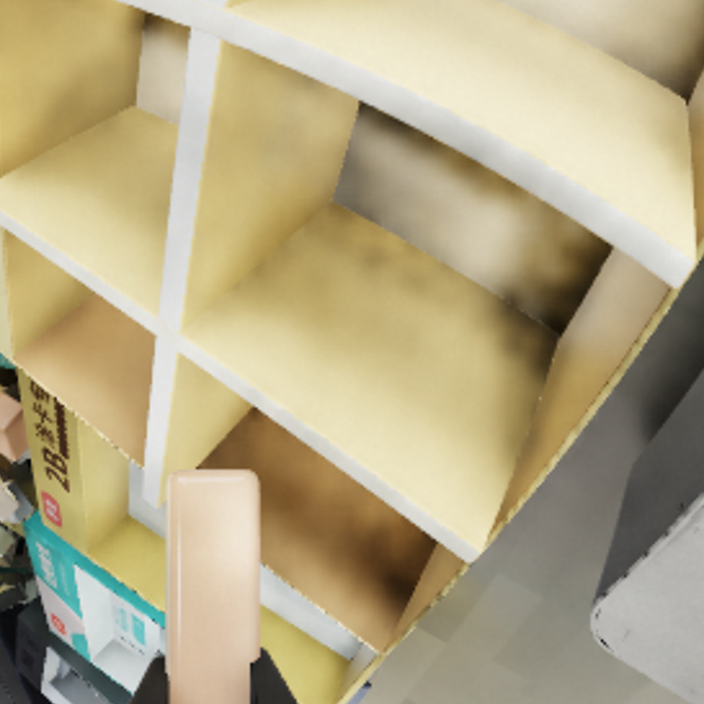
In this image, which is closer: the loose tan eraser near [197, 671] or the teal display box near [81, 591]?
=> loose tan eraser
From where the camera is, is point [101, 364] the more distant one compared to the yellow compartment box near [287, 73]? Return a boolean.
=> True
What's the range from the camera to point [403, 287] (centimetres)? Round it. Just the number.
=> 14
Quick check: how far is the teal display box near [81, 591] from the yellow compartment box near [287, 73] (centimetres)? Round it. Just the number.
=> 27
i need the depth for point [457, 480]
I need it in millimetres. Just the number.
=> 110
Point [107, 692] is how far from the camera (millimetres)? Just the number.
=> 379
